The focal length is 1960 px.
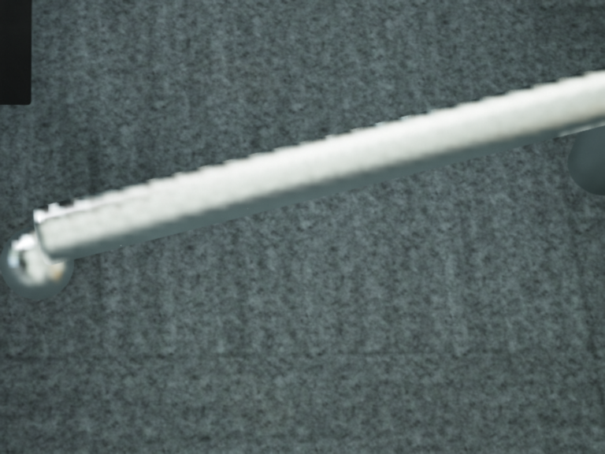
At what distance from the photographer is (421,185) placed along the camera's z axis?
5.649ft

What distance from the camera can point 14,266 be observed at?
157.4 cm

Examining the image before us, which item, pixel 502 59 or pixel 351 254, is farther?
pixel 502 59

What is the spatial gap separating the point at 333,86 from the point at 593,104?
26.0cm

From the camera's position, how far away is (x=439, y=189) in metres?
1.722

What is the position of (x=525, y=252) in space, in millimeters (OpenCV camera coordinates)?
(194, 22, 1699)

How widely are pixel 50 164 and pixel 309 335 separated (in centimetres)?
27.2

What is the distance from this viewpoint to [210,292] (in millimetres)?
1640

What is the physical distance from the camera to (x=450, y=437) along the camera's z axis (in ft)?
5.239

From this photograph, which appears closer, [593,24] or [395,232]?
[395,232]

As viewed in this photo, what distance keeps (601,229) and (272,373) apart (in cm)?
33.1

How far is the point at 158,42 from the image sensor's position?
5.801 feet

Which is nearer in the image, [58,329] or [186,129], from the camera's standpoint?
[58,329]

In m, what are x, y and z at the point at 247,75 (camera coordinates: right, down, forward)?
(-0.049, -0.137, 1.761)

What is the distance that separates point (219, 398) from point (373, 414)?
0.415 ft

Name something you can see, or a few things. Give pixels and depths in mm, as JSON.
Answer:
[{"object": "furniture leg", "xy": [198, 190], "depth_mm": 1564}]

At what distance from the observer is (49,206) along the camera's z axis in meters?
1.558

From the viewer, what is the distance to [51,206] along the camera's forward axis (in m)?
1.557
